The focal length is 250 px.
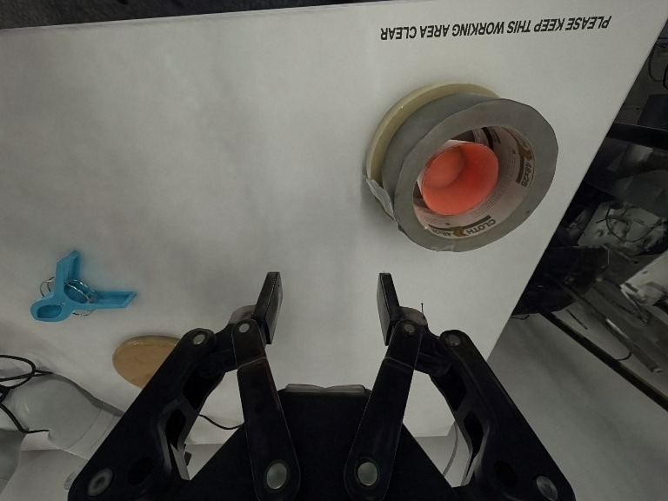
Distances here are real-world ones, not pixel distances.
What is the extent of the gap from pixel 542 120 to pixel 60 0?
1190 mm

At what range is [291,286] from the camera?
315mm

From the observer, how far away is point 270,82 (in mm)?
191

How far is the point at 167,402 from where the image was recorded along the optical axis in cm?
8.9

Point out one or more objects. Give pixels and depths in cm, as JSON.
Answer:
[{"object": "grey duct tape roll", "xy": [437, 118], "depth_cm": 14.6}, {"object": "masking tape", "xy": [404, 104], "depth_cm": 17.9}, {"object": "blue plastic clamp", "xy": [71, 298], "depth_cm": 29.9}]

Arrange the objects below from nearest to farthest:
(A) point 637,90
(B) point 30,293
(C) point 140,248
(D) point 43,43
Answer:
1. (D) point 43,43
2. (C) point 140,248
3. (B) point 30,293
4. (A) point 637,90

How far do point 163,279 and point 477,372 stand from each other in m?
0.334

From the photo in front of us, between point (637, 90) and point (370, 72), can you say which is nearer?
point (370, 72)

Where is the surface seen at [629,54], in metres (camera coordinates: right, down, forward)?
(0.215, -0.143, 0.184)

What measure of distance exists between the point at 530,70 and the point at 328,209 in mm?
190

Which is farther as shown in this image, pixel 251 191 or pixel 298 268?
pixel 298 268

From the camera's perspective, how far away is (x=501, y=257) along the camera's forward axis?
0.291 meters

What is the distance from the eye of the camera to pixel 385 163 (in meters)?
0.192

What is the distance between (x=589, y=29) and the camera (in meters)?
0.176

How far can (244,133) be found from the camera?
0.212m

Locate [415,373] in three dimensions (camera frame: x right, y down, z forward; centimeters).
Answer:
(14.1, 21.3, 43.7)

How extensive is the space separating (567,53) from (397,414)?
266 millimetres

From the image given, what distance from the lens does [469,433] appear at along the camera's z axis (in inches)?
3.84
